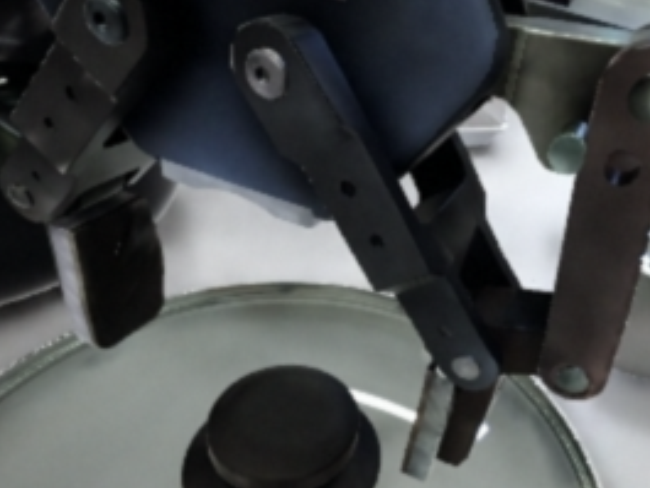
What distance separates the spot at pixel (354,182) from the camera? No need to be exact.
Roughly 8 centimetres.
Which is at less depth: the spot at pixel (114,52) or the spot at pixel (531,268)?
The spot at pixel (114,52) is the nearer one.
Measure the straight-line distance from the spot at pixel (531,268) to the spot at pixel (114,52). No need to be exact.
Roughly 29 centimetres in a straight line.
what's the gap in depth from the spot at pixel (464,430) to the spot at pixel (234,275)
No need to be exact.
Close to 21 centimetres.
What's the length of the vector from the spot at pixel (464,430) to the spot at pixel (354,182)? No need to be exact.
The distance is about 6 centimetres.
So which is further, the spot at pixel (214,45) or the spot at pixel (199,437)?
Probably the spot at pixel (199,437).
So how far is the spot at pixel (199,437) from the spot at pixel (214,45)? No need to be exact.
Estimated: 13 centimetres.
